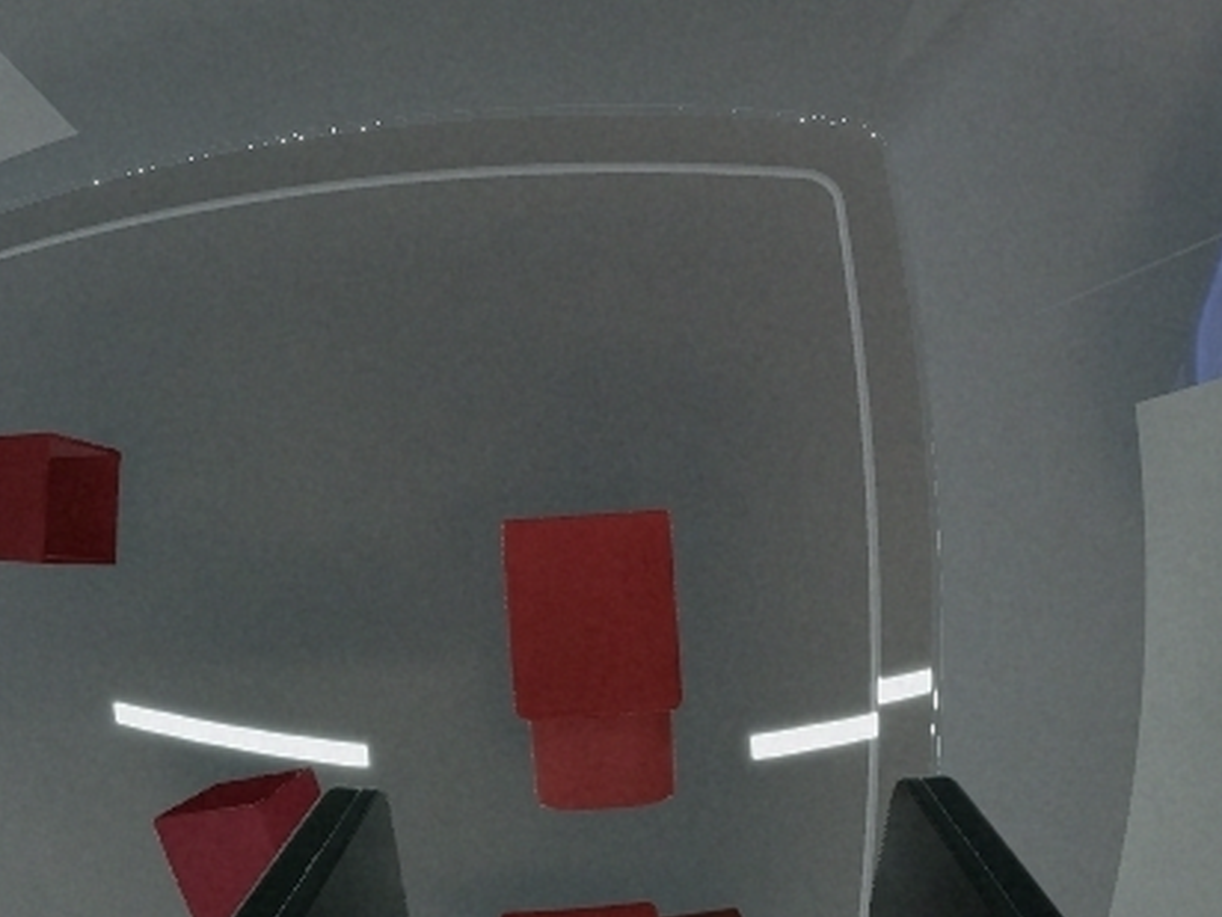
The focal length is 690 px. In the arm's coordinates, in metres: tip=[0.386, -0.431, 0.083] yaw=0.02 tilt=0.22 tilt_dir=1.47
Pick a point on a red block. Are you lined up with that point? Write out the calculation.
Red block: at (615, 633)
Where the gripper would land: (619, 729)
Gap right in the picture: about -0.001 m
Gap up in the picture: about 0.018 m
Picture right, in the arm's axes = (cos(yaw), sin(yaw)) = (cos(0.02), sin(0.02)) = (1.000, 0.020)
Picture up, in the arm's axes = (-sin(yaw), cos(yaw)) = (-0.020, 1.000)
Move = gap right * picture right + gap up * picture up = -0.001 * (1.000, 0.020) + 0.018 * (-0.020, 1.000) = (-0.001, 0.018) m
Goal = tip + move = (0.386, -0.431) + (-0.001, 0.018) = (0.385, -0.413) m
Distance to move = sqrt((-0.001)^2 + 0.018^2) = 0.018 m
Lined up (within 0.02 m)? 0.018 < 0.02, so yes
